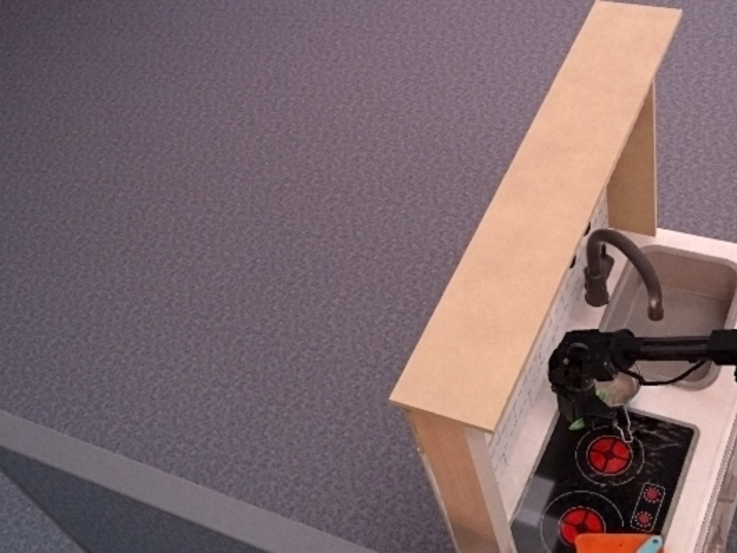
Compared with the spot at (533, 198), is the spot at (284, 338) closer to the camera?

No

For the spot at (300, 271) and the spot at (397, 550), how much farther from the camera is the first? A rough figure will do.

0.5m

What's the spatial distance between the spot at (300, 271) and the spot at (284, 338)? A rough figure will do.

0.2m

How far away from the viewer does the spot at (138, 365) sit? A rough figure will do.

2.5m

Distance of the spot at (291, 183) relative to the spot at (10, 526)? A rough figure will do.

1.1m

What's the depth to the spot at (10, 526)? A rough figure will do.

2.3m

